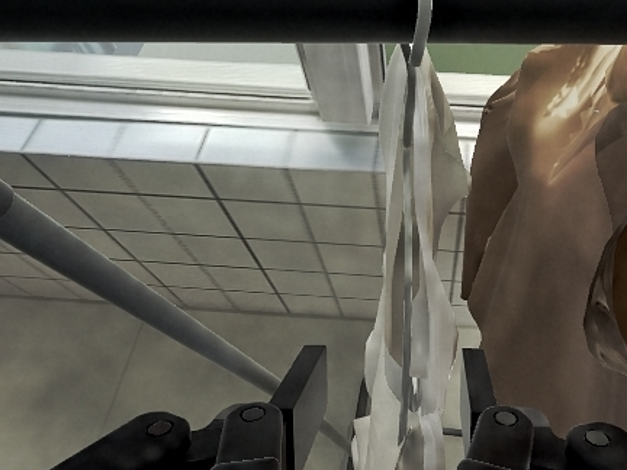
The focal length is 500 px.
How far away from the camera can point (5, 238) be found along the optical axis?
12.12 inches

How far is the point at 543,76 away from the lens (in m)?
0.376

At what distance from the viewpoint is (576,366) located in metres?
0.239

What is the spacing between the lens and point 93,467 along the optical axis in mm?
107

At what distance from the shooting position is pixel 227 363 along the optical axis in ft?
1.758

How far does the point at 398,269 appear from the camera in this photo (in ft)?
1.393

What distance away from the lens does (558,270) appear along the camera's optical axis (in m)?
0.261

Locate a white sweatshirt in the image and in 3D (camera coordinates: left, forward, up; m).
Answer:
[395,382], at (-0.039, 0.213, -0.061)

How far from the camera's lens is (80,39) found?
158 millimetres

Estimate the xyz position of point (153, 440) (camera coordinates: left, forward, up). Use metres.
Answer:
(0.028, 0.114, -0.041)

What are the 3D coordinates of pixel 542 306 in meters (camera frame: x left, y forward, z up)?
(-0.148, 0.292, -0.045)
